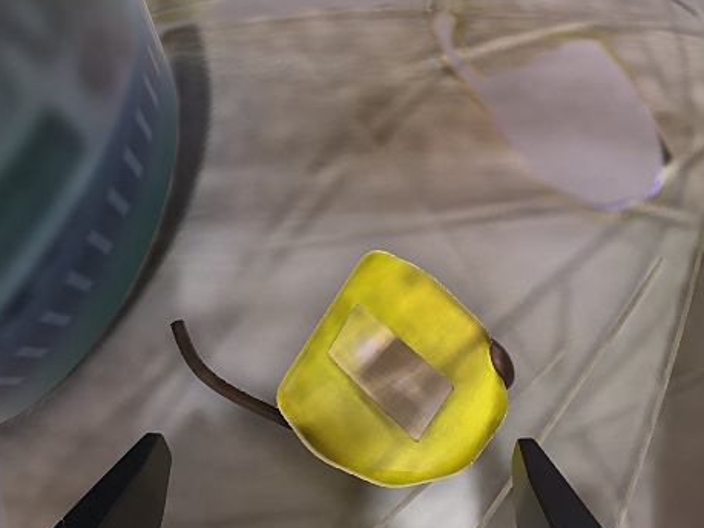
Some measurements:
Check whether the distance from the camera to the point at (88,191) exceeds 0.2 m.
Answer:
No.
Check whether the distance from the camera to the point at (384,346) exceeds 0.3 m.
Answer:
No.
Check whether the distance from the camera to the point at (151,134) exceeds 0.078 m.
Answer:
Yes.
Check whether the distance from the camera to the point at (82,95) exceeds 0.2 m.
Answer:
No.
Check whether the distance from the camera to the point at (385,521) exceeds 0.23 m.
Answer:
No.
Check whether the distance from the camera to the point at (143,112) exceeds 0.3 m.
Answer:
No.
